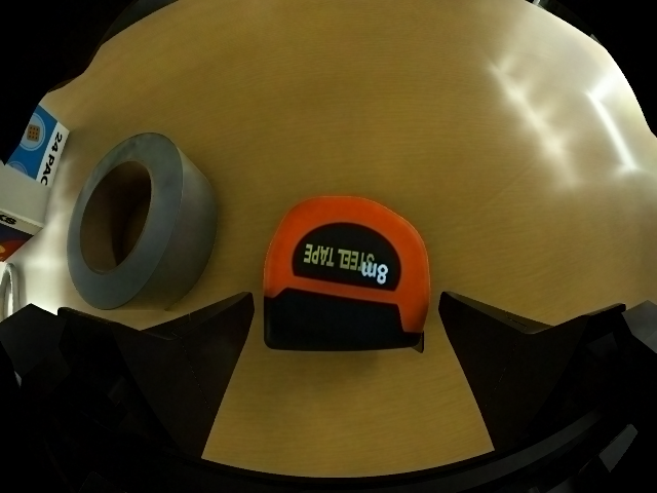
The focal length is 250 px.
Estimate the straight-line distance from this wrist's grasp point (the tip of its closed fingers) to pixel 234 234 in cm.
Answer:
9.8

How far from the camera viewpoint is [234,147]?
0.180 meters

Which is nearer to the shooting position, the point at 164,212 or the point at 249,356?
the point at 164,212

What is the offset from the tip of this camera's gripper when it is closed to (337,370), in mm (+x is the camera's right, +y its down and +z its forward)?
(-3, 51, 35)

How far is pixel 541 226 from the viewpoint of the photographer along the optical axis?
0.160 meters

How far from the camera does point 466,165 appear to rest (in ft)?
0.565

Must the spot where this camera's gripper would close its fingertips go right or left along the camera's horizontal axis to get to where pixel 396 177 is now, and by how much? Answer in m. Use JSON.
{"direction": "right", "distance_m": 0.040}

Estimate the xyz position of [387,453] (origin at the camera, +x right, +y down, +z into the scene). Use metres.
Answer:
(0.041, 0.143, 0.127)

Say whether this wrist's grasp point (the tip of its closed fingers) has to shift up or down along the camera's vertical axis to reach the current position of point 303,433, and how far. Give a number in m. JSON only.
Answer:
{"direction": "down", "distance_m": 0.099}

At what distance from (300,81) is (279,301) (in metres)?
0.197

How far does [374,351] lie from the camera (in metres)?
0.145

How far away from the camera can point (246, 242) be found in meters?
0.162

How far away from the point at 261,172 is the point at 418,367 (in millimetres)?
174

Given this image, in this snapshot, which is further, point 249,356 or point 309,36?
point 309,36

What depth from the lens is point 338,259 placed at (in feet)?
0.368

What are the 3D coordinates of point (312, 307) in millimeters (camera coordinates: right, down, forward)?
(-7, 27, 108)

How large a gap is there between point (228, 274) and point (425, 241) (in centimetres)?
13.5

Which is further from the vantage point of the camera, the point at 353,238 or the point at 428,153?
the point at 428,153

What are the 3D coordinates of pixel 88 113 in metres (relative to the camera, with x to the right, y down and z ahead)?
(-0.368, -0.204, 0.214)

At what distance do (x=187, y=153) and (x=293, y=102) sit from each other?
0.334ft

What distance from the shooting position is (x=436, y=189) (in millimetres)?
168

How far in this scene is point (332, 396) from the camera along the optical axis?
0.455 ft

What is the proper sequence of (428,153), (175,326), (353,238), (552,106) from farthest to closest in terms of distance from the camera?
(552,106), (428,153), (353,238), (175,326)

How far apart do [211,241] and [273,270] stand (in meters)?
0.072

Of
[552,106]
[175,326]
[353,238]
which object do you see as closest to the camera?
[175,326]

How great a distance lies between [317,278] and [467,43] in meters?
0.359

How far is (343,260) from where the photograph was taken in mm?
112
